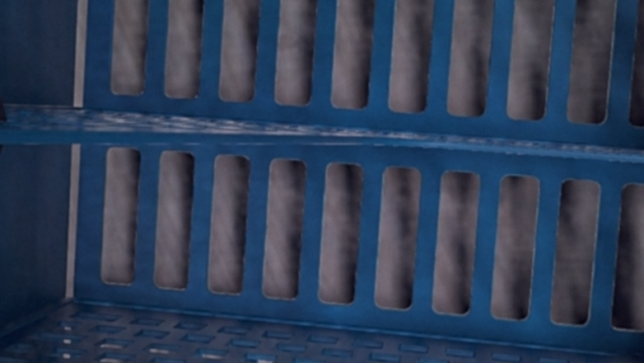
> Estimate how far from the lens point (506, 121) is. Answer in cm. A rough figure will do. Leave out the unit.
38
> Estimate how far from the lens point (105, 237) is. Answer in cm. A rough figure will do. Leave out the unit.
43
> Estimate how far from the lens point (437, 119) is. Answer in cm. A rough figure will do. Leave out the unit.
39
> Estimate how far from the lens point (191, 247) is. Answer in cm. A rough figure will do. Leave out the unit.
40
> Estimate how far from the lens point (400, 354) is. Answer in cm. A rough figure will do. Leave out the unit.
36
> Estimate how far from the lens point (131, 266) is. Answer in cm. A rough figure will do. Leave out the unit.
43
